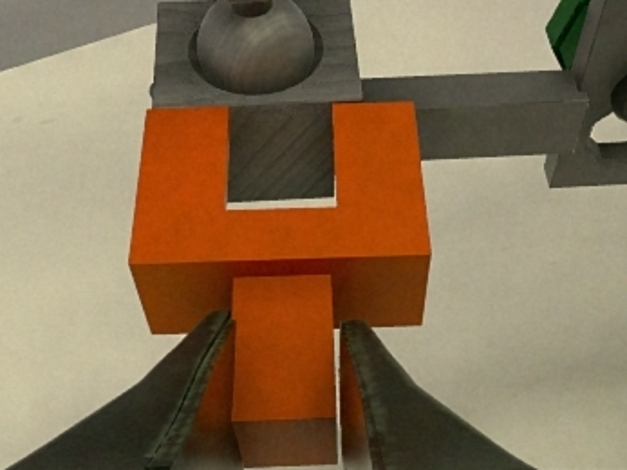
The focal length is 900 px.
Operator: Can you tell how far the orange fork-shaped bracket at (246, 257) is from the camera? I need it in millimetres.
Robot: It's roughly 143 millimetres from the lens.
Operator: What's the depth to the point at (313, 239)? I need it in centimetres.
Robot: 14.5 centimetres or so.
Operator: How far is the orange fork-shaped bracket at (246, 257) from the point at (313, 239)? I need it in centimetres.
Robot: They're about 1.1 centimetres apart.
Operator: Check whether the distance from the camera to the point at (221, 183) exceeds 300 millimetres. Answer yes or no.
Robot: no
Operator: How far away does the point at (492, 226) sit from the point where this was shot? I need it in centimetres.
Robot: 35.5 centimetres or so.
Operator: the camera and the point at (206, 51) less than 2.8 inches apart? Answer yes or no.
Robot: no
